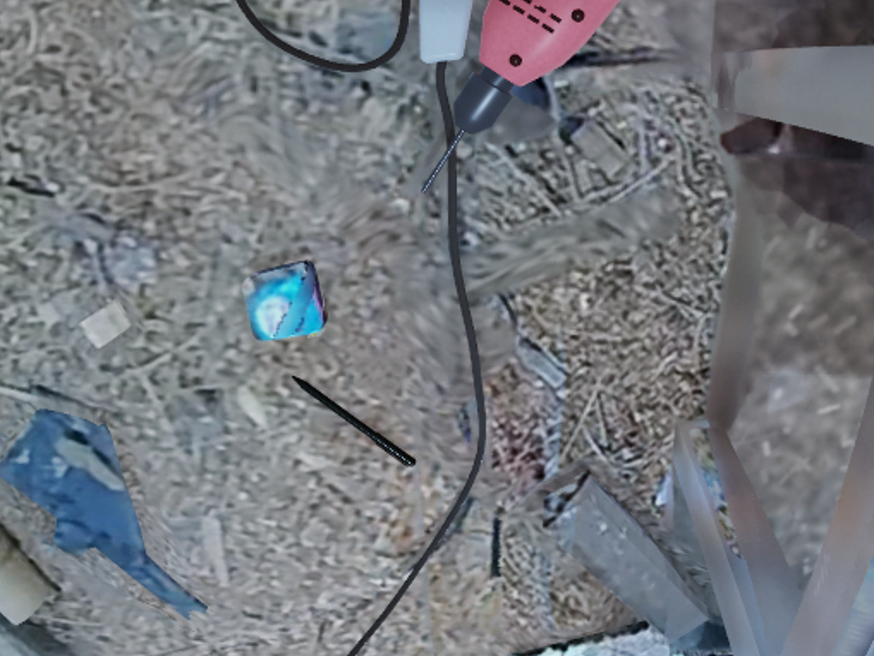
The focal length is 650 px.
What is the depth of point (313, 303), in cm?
49.9
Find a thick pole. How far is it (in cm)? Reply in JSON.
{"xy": [12, 586], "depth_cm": 64.2}
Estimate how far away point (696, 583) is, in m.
0.632
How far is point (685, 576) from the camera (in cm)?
62.0
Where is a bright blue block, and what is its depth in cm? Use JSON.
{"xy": [296, 294], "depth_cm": 49.3}
